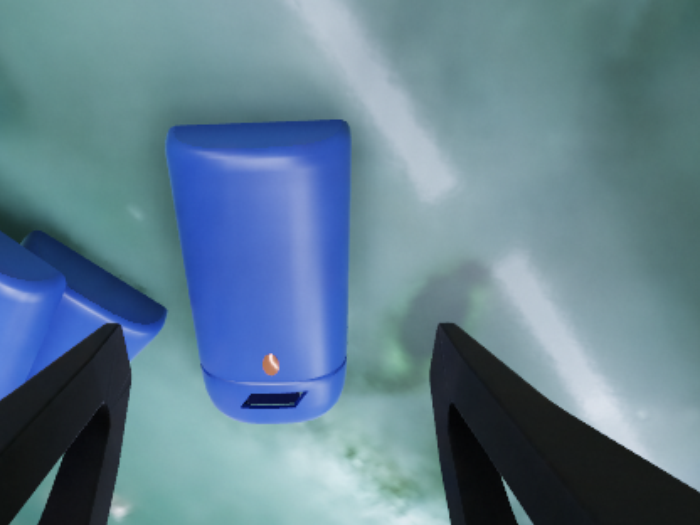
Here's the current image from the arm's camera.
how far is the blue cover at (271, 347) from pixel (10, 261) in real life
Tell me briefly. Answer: It's about 66mm.
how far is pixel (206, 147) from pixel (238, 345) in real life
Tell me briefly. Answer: It's about 55mm.
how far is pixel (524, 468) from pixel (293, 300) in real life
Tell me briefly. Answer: It's about 86mm.
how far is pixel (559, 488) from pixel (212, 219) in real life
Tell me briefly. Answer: It's about 95mm.
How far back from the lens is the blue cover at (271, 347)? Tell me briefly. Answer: Around 162mm.
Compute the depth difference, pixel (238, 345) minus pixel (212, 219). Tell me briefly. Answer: 22mm more distance.
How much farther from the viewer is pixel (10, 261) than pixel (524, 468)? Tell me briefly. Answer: Something like 60mm.
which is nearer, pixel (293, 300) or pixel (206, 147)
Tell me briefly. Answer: Pixel (206, 147), it seems.
